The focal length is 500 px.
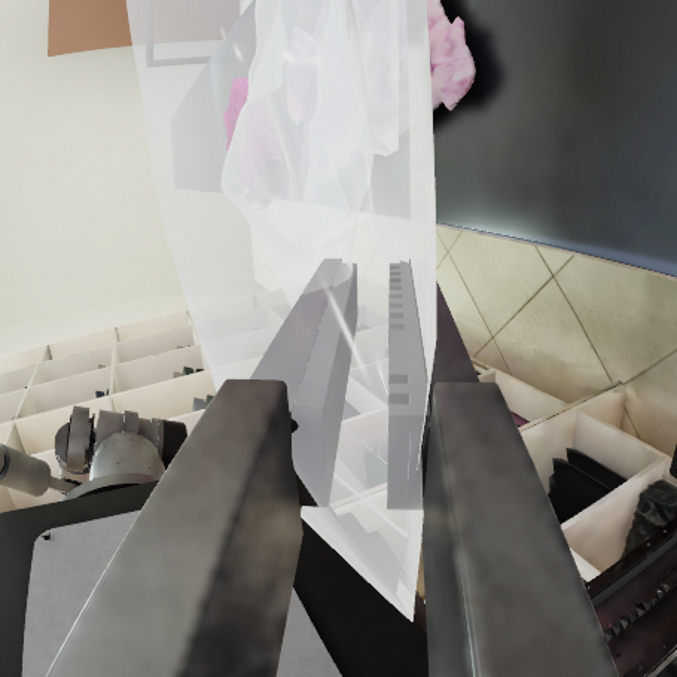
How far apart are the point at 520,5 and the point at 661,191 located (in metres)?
0.132

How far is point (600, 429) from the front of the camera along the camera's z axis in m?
1.155

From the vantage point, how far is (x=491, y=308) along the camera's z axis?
185.5 cm

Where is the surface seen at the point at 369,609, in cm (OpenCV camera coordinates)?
(1.3, 12.7, 20.9)

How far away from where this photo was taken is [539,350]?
1.651m

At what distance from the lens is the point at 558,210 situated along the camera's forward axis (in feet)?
0.758

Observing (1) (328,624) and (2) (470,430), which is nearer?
(2) (470,430)

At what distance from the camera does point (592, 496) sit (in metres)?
1.067

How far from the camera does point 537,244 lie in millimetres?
254

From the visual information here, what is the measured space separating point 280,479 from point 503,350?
1.905m

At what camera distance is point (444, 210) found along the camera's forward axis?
12.82 inches

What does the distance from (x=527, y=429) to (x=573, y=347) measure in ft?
1.551

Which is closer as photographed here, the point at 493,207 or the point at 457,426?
the point at 457,426

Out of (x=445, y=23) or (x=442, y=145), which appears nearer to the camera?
(x=445, y=23)

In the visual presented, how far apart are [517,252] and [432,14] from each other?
1511 millimetres

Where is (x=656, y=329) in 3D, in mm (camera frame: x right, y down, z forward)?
(881, -25, 1181)

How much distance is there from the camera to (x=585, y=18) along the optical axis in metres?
0.180
